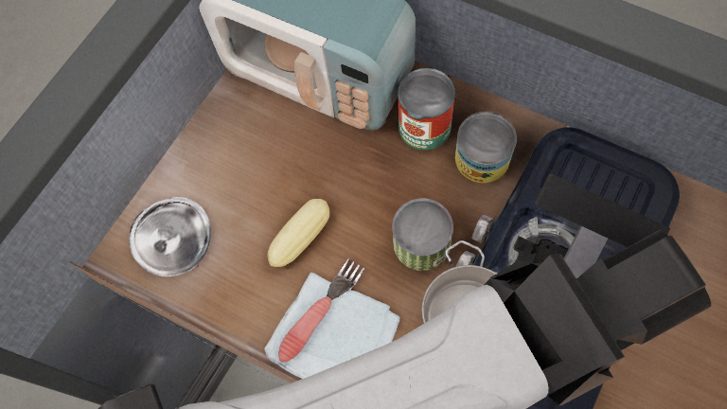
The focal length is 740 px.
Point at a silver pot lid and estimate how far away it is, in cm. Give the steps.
Location: (180, 238)
Opposite edges: (128, 236), (211, 236)
Size in the image = 211 − 128 = 83 px
True size ≈ 9.4 cm
Distance from the camera = focal length × true size / size in the image = 740 × 9.4 / 83 = 83.8 cm
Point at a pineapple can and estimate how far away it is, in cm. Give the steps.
Location: (488, 173)
Opposite edges: (455, 159), (507, 170)
Size in the image = √((507 − 455)² + (170 − 159)²) = 53 px
True size ≈ 5.9 cm
Distance from the camera = focal length × true size / size in the image = 740 × 5.9 / 53 = 82.4 cm
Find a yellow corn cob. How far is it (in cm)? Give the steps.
Location: (282, 250)
Opposite edges: (269, 264), (326, 202)
Size in the image = √((326 − 269)² + (264 − 202)²) = 84 px
True size ≈ 9.3 cm
Distance from the camera = focal length × true size / size in the image = 740 × 9.3 / 84 = 81.9 cm
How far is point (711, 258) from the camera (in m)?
0.79
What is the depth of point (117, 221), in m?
0.85
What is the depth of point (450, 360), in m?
0.36
